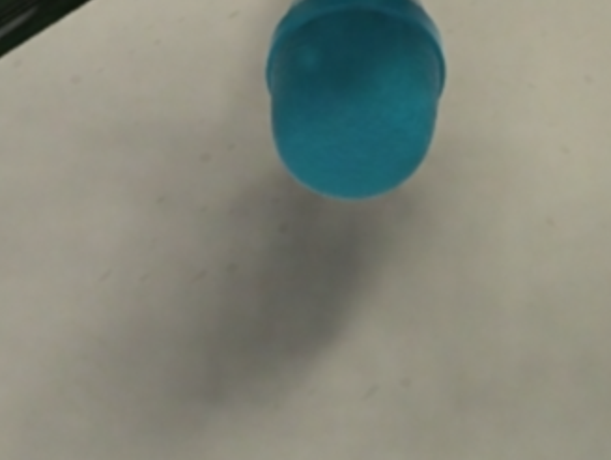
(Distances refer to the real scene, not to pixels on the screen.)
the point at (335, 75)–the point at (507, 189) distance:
5in
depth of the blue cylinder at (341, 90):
9in
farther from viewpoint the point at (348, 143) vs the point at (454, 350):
the point at (454, 350)
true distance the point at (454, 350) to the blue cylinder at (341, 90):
4in
